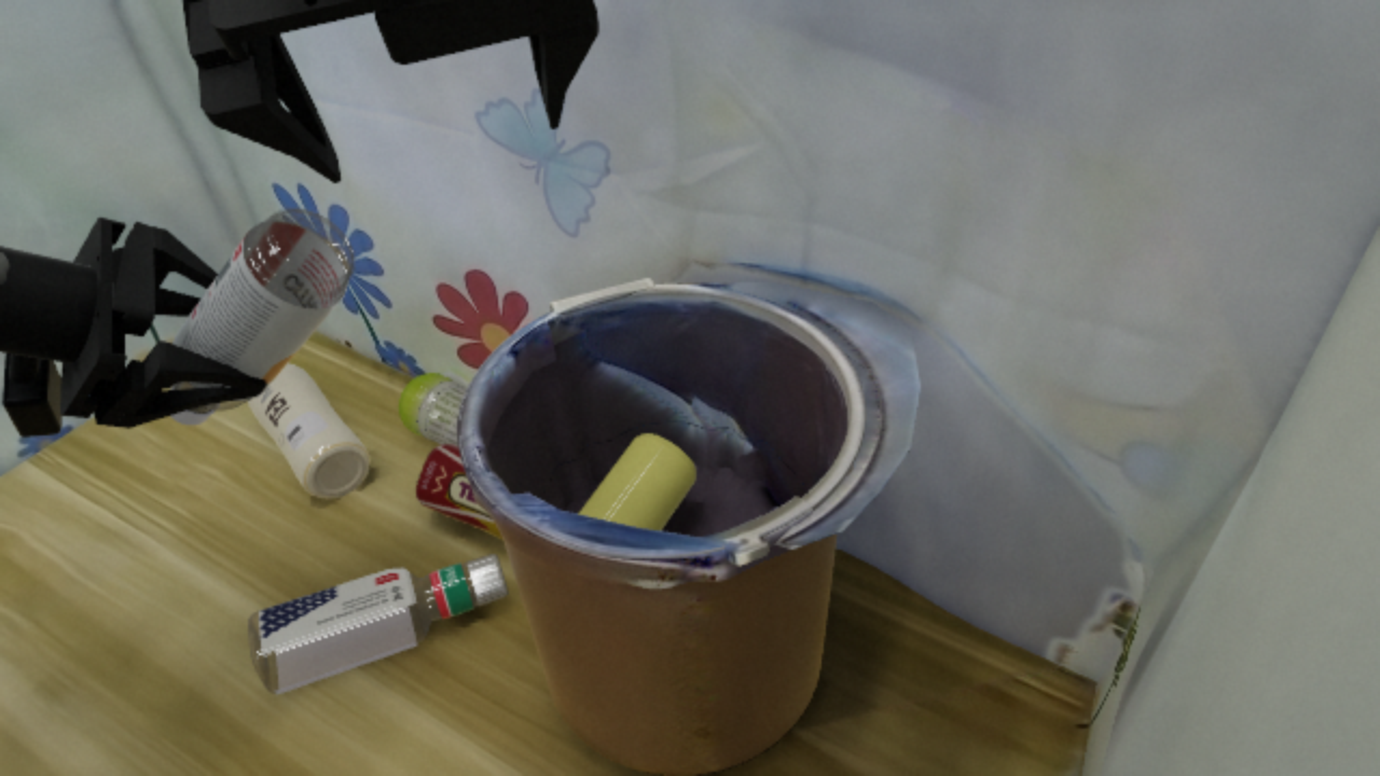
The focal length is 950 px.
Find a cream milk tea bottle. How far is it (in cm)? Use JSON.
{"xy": [320, 462], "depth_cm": 88.0}
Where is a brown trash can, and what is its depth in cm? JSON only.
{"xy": [714, 664], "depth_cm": 59.3}
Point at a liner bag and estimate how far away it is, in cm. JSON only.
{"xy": [527, 430], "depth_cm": 67.1}
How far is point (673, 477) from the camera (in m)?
0.695
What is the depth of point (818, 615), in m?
0.648
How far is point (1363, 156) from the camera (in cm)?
42.2
